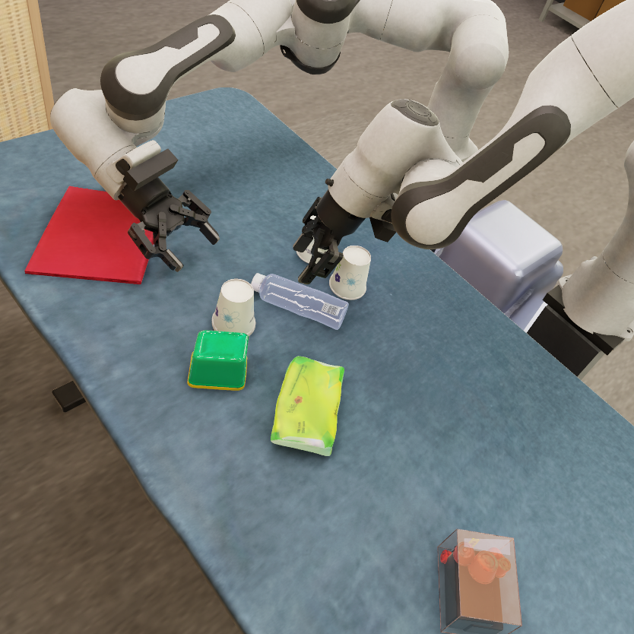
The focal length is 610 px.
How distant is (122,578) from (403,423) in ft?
2.933

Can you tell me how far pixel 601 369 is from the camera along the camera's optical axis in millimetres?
2197

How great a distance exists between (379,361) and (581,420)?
38.1 centimetres

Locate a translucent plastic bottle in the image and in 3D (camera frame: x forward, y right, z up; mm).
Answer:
[302,299], at (1085, -25, 31)

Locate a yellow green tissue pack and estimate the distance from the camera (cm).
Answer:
[309,420], 94.2 cm

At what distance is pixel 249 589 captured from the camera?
817 millimetres

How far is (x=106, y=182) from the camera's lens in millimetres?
1013

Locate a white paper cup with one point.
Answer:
(229,311)

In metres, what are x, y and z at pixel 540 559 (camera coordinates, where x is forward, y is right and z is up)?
(0.910, 0.335, -0.364)

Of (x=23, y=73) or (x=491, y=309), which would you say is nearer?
(x=491, y=309)

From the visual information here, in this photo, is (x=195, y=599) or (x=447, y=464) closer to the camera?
(x=447, y=464)

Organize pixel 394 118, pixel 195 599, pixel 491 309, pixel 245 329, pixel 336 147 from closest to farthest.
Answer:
pixel 394 118 < pixel 245 329 < pixel 491 309 < pixel 195 599 < pixel 336 147

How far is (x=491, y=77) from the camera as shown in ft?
3.695

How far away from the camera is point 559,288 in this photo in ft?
4.164

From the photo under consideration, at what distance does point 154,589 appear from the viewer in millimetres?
1493

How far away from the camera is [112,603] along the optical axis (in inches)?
57.50

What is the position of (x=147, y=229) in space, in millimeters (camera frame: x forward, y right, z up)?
(1036, -285, 149)

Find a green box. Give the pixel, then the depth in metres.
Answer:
[219, 358], 0.949 metres

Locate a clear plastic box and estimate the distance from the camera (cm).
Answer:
(462,565), 80.1 cm

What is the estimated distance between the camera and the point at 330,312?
1.080m

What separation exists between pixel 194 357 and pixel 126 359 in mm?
134

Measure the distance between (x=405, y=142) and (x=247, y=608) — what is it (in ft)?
2.142
